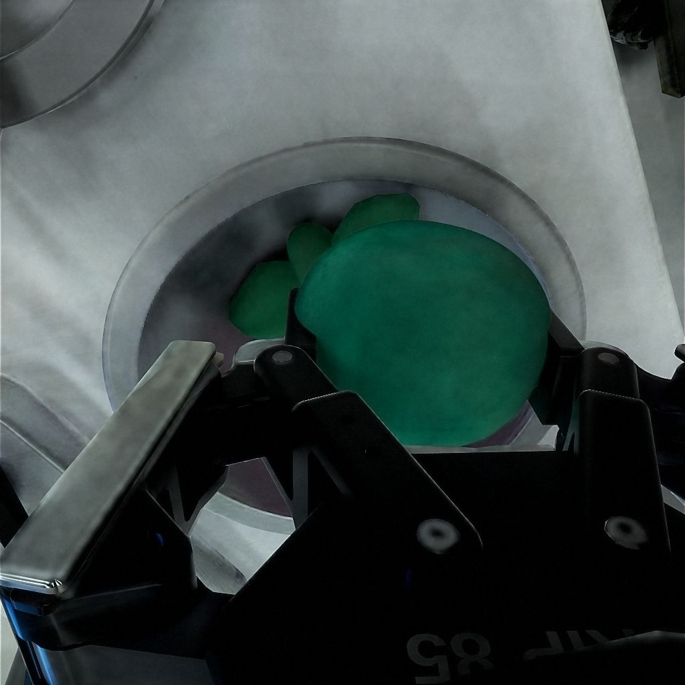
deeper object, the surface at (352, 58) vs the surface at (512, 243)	the surface at (512, 243)
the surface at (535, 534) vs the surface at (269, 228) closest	the surface at (535, 534)
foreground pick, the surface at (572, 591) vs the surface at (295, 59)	the surface at (572, 591)
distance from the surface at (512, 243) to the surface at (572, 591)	5.4 inches
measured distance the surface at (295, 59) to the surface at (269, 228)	3.3 inches
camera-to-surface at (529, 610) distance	2.9 inches
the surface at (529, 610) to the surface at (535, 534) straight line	0.5 inches
